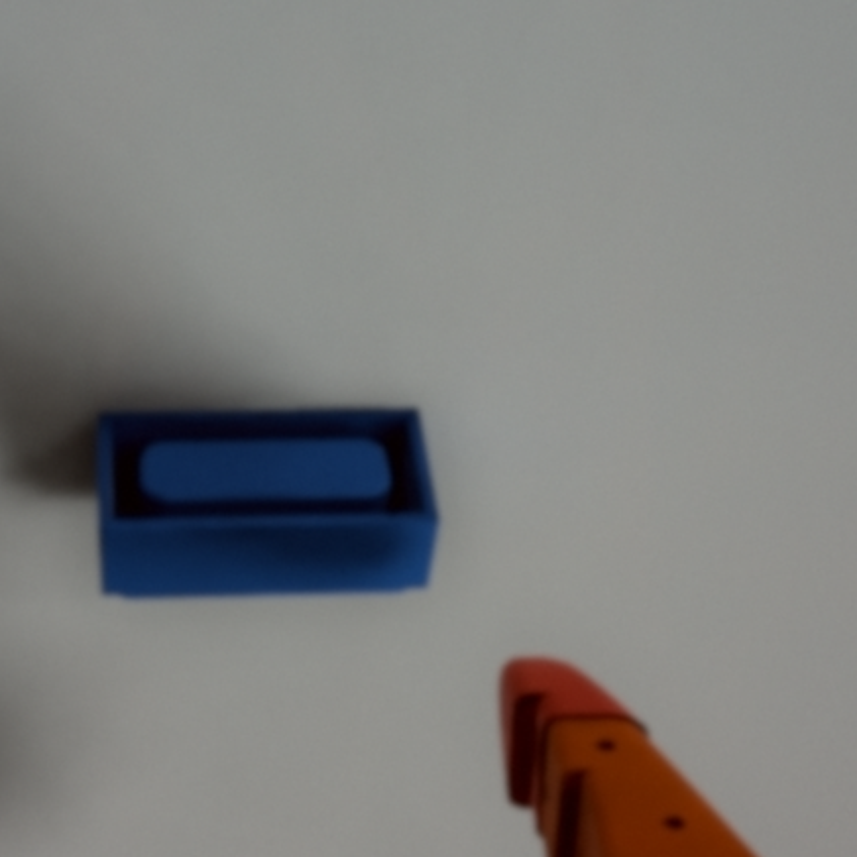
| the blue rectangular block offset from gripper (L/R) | left by 10 mm |
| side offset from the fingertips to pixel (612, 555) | right by 31 mm |
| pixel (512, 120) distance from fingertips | 51 mm |
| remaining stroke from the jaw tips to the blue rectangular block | 15 mm |
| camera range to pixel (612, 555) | 187 mm |
